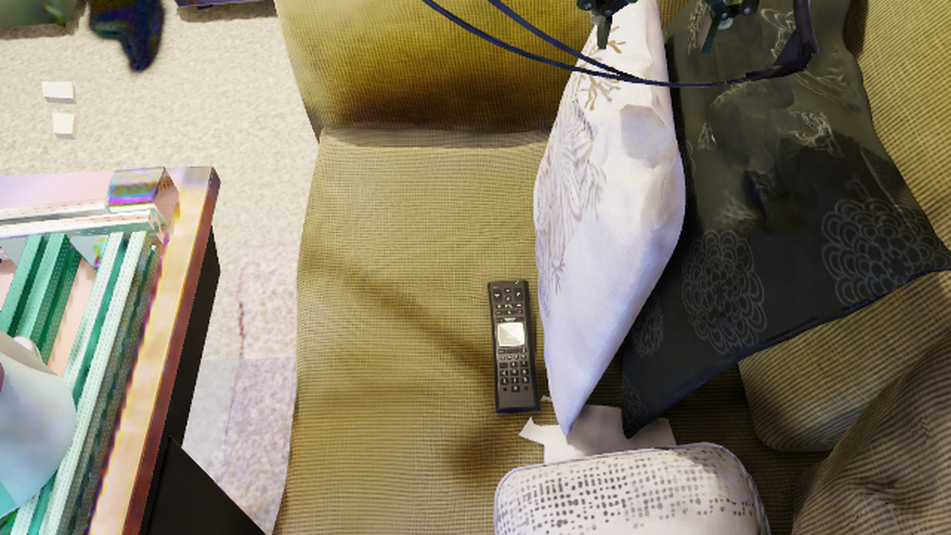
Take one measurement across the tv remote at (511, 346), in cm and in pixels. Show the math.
True span ≈ 5.1 cm
Edges: (493, 348), (533, 345)
Span in pixels = √((533 - 493)² + (348 - 345)²) = 40 px
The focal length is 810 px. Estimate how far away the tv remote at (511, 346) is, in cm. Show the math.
Depth = focal length · true span / span in pixels = 810 · 5.1 / 40 = 103.3 cm
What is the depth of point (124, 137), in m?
1.929
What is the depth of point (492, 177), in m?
1.239
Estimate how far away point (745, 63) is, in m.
0.850
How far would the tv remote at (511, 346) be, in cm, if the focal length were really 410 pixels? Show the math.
Depth = focal length · true span / span in pixels = 410 · 5.1 / 40 = 52.3 cm
